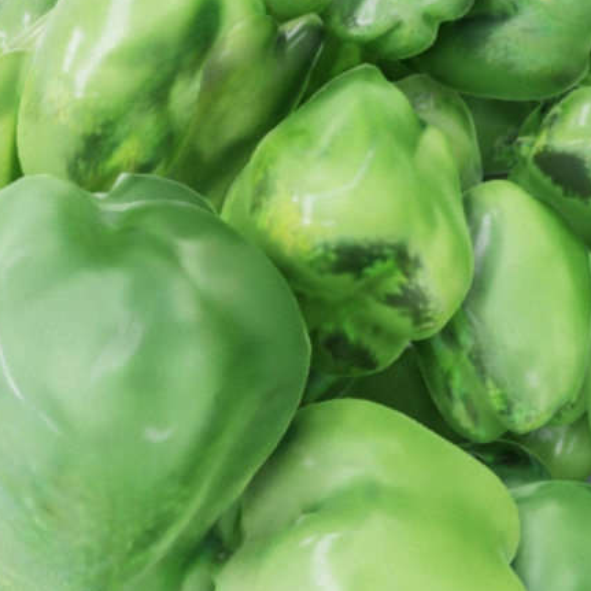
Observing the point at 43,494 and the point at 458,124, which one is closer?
the point at 43,494

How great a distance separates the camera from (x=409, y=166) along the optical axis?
142mm

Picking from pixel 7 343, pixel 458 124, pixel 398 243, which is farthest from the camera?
pixel 458 124

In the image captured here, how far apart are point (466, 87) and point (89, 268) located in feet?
0.594

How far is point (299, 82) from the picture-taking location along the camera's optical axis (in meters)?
0.168

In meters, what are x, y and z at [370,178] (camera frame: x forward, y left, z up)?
(0.125, -0.017, 0.027)

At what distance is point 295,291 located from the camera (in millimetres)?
144

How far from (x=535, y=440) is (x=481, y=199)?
0.107 metres

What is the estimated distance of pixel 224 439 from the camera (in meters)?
0.089

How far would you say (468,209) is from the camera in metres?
0.183

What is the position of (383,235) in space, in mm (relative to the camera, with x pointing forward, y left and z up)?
(125, -20, 14)

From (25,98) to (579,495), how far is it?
21.7 cm

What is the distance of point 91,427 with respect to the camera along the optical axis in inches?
2.95

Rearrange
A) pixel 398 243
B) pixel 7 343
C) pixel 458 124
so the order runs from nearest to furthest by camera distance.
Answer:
1. pixel 7 343
2. pixel 398 243
3. pixel 458 124

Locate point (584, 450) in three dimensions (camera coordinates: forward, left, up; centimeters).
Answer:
(20.0, -12.2, -6.4)

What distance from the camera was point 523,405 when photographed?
0.167m

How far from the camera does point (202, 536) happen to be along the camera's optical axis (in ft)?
0.406

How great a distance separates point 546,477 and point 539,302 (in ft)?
0.236

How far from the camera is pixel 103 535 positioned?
0.084m

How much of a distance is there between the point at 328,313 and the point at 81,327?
8.1 centimetres

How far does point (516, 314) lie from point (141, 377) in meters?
0.131

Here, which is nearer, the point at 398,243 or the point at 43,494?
the point at 43,494

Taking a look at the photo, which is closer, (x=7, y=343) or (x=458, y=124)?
(x=7, y=343)
